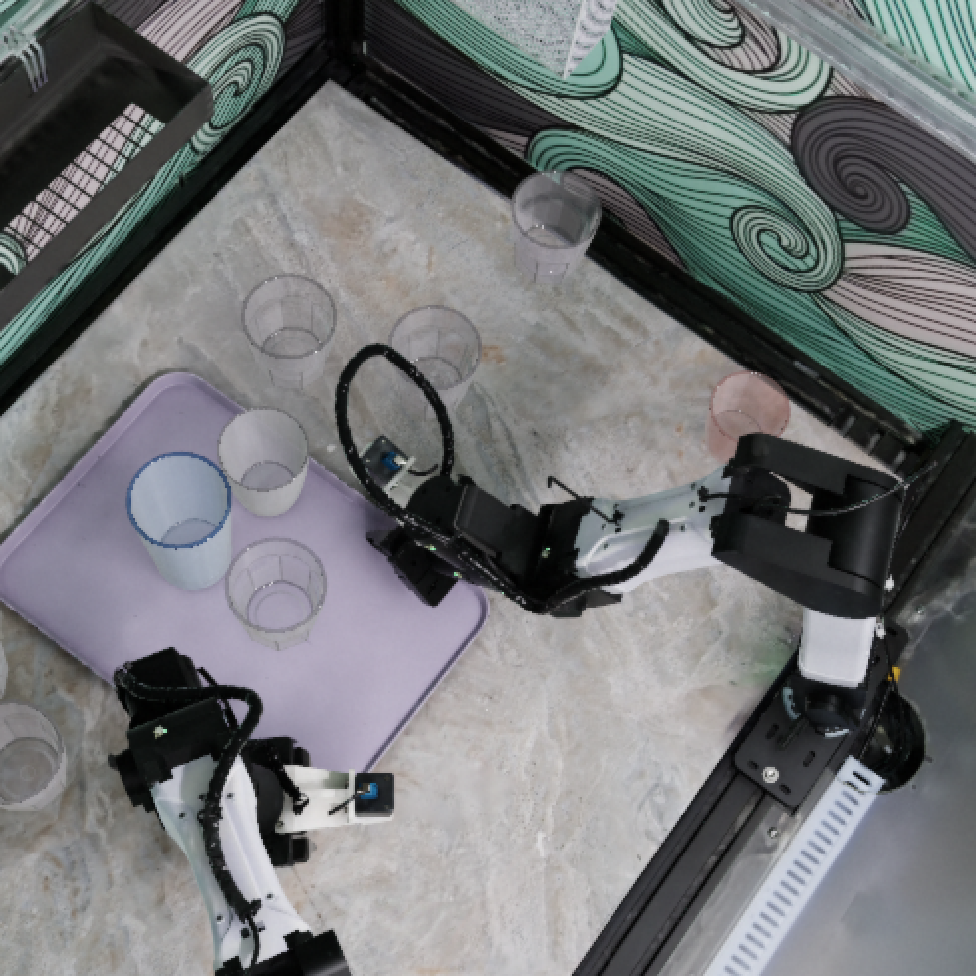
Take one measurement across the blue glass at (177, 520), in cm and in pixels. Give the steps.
Physical span ≈ 8.4 cm
Endpoints: (131, 520), (230, 520)
Span in the image = 230 − 131 = 99 px
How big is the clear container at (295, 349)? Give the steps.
Physical span ≈ 10.9 cm
Endpoints: (288, 273), (288, 388)
Span in the image = 388 − 273 = 115 px
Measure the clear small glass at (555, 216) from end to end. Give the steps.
Physical span ≈ 10.9 cm
Endpoints: (550, 282), (559, 169)
Span in the image = √((559 − 550)² + (282 − 169)²) = 113 px
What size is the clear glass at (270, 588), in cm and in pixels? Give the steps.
Physical span ≈ 8.5 cm
Endpoints: (227, 570), (320, 610)
Span in the image = √((320 − 227)² + (610 − 570)²) = 101 px
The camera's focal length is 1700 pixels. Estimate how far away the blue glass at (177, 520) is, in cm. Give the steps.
Distance = focal length × physical span ÷ span in the image = 1700 × 8.4 ÷ 99 = 144.2 cm
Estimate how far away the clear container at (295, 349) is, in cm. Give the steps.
Distance = focal length × physical span ÷ span in the image = 1700 × 10.9 ÷ 115 = 161.1 cm
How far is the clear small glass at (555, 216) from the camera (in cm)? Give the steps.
Distance = focal length × physical span ÷ span in the image = 1700 × 10.9 ÷ 113 = 164.0 cm
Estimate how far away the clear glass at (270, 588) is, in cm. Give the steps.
Distance = focal length × physical span ÷ span in the image = 1700 × 8.5 ÷ 101 = 143.1 cm
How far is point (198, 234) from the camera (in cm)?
161.4
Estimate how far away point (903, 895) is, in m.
1.474
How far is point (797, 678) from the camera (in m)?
1.383
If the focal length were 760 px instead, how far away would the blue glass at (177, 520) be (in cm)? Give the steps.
Distance = focal length × physical span ÷ span in the image = 760 × 8.4 ÷ 99 = 64.5 cm
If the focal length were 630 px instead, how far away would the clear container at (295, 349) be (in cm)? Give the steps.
Distance = focal length × physical span ÷ span in the image = 630 × 10.9 ÷ 115 = 59.7 cm
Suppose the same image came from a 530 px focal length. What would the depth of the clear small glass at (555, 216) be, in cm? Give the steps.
Distance = focal length × physical span ÷ span in the image = 530 × 10.9 ÷ 113 = 51.1 cm
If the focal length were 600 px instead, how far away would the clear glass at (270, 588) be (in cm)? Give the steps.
Distance = focal length × physical span ÷ span in the image = 600 × 8.5 ÷ 101 = 50.5 cm
